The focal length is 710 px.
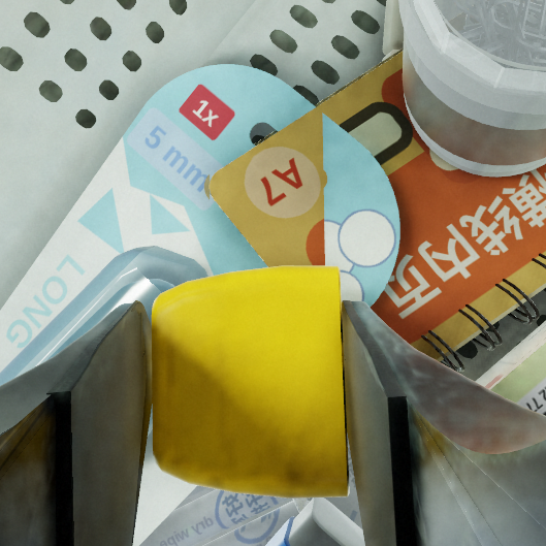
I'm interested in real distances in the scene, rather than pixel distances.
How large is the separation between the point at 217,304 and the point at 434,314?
65mm

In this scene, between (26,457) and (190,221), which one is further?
(190,221)

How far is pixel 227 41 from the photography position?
21.6cm

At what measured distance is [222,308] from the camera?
140 millimetres

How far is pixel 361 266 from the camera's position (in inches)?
7.00

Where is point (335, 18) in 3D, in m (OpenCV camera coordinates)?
(0.019, -0.077, 0.213)

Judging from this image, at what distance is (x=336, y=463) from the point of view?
13.4cm

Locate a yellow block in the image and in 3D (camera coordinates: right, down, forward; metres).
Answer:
(283, 435), at (0.002, 0.031, 0.135)

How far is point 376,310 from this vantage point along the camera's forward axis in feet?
0.588

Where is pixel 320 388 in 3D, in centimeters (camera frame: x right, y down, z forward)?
(0.9, 2.2, 13.6)

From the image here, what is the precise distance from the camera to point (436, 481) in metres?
0.077

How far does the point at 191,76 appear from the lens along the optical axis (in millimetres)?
194

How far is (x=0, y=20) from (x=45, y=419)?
0.105 m

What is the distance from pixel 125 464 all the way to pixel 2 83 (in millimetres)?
97

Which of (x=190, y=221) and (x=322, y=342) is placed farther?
(x=190, y=221)

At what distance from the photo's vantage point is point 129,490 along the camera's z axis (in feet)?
0.419

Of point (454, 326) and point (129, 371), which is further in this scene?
point (454, 326)

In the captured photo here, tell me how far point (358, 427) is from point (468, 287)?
7.0 cm
